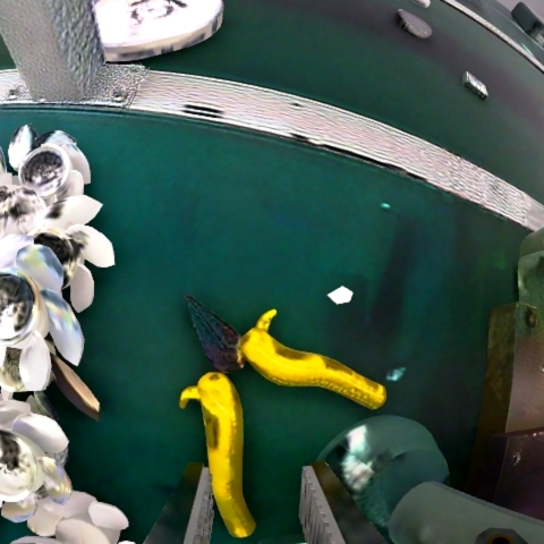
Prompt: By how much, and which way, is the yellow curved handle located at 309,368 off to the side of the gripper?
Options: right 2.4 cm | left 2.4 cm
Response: right 2.4 cm

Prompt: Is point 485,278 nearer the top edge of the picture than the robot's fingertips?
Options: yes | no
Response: yes

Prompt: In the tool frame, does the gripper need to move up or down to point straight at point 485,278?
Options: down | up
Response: up

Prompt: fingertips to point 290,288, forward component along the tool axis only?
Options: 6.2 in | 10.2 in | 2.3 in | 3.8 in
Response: 2.3 in

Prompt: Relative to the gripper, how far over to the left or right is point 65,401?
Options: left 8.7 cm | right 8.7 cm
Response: left 8.7 cm

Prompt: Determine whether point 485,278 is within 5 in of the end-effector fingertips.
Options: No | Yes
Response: No

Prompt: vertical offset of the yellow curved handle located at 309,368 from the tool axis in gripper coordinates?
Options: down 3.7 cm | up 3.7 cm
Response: up 3.7 cm

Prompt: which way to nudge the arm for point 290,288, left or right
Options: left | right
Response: right

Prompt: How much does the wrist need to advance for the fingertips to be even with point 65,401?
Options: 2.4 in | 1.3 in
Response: 1.3 in

